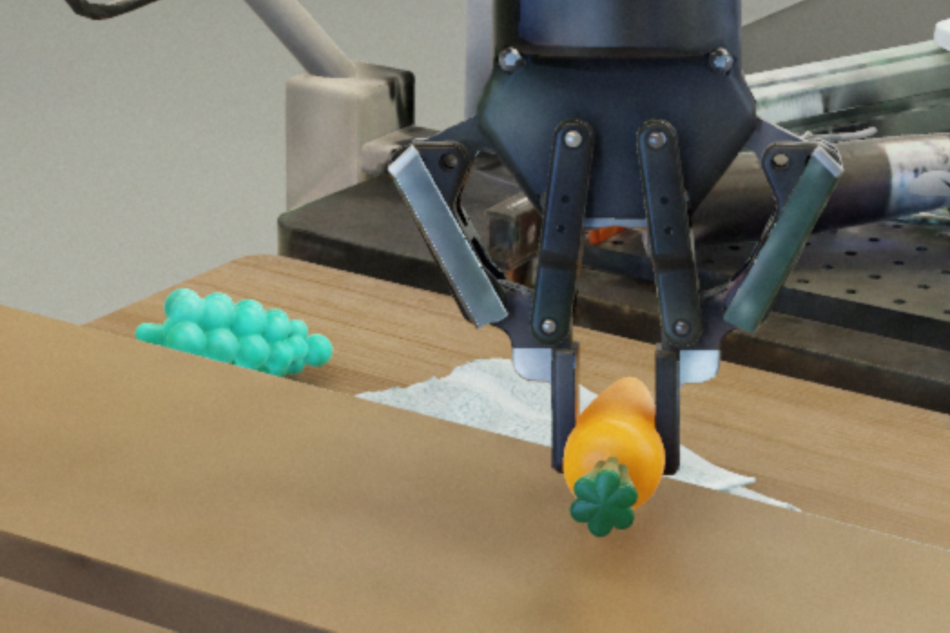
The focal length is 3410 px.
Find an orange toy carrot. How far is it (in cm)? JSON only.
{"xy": [615, 485], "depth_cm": 97.5}
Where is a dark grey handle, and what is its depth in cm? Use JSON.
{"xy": [867, 198], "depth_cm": 162.1}
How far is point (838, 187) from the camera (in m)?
1.618
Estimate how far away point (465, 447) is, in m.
1.101
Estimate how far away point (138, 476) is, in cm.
107.3
